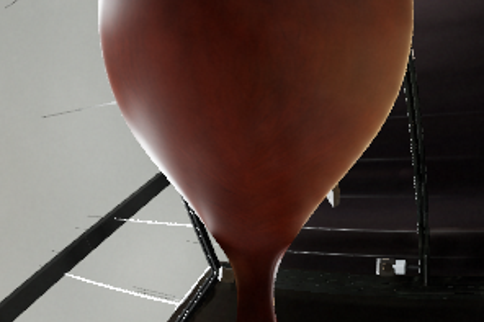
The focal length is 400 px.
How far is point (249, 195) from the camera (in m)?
0.101
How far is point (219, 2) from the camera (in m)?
0.074
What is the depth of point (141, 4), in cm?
7.8
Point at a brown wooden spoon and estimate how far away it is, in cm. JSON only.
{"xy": [280, 2], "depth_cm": 7.4}
